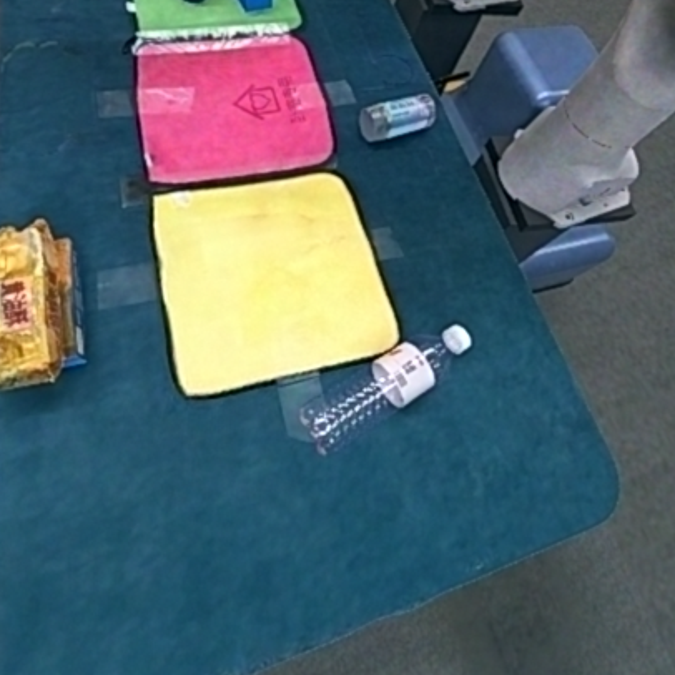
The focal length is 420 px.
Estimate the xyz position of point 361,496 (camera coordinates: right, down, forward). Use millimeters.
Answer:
(27, 164, 512)

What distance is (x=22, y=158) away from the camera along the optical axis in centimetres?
52.7

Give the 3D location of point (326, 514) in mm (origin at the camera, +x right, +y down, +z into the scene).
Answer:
(-12, 179, 502)

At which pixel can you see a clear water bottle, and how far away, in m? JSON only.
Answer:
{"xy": [411, 368], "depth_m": 0.491}

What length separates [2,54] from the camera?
55.6 centimetres

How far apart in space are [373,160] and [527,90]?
0.351 meters

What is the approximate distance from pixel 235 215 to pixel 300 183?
0.358ft

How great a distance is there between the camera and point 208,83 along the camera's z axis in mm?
603

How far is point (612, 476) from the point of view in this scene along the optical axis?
571mm

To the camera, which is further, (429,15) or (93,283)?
(429,15)

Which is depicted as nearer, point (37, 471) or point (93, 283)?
point (37, 471)

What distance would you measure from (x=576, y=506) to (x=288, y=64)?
76.3cm

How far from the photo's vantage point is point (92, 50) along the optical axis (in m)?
0.584

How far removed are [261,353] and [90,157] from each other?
37.2cm

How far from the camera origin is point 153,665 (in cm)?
44.8

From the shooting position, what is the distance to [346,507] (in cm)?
50.7

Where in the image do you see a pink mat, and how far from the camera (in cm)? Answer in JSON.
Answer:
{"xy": [218, 95], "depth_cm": 60.1}

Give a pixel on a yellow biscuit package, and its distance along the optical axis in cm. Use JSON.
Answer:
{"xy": [12, 315], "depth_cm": 41.4}

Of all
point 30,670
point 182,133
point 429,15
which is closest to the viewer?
point 30,670

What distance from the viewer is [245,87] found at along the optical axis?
0.614 m

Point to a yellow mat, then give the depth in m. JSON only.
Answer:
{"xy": [305, 260], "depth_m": 0.562}
